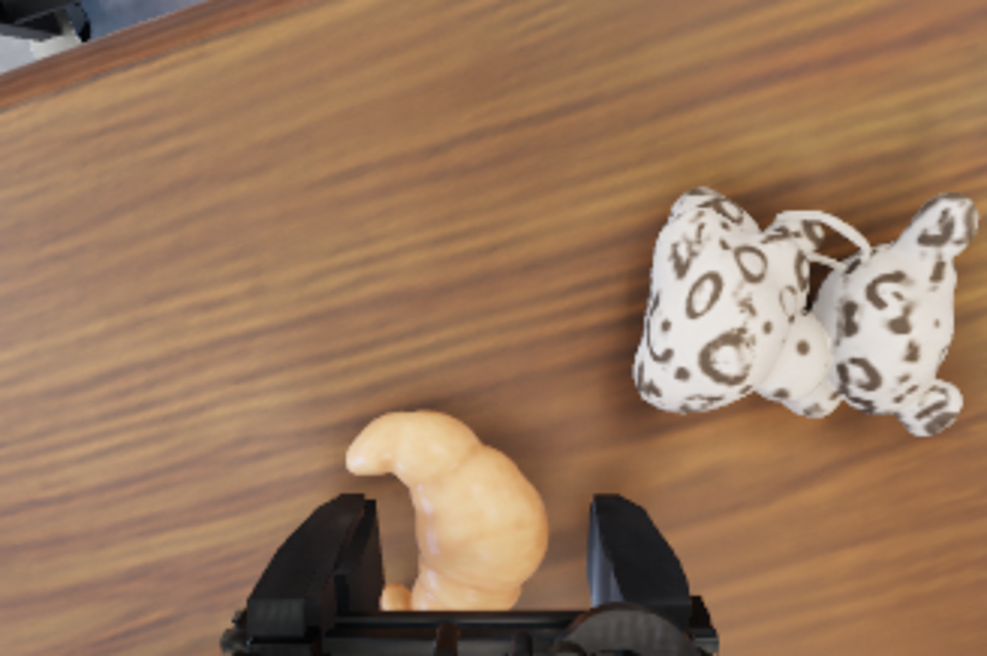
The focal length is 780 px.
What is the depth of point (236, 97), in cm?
17.3
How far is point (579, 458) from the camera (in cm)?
20.6
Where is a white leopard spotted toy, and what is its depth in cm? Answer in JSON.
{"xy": [726, 305], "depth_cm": 15.3}
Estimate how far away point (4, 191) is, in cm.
17.9
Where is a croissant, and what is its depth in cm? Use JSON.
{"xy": [440, 455], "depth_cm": 18.5}
